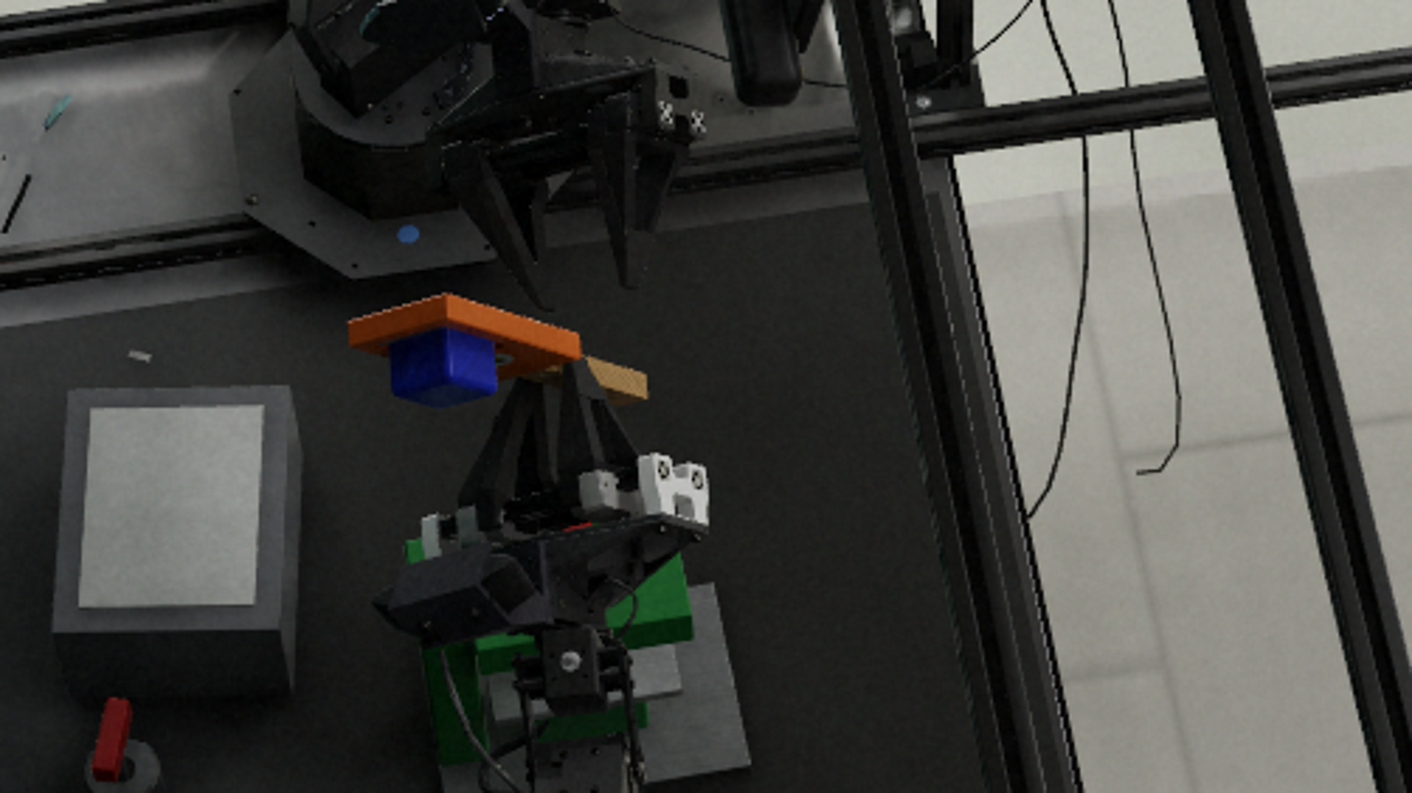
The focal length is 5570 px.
the grey box breadth	14 cm
depth at the blue block	276 cm
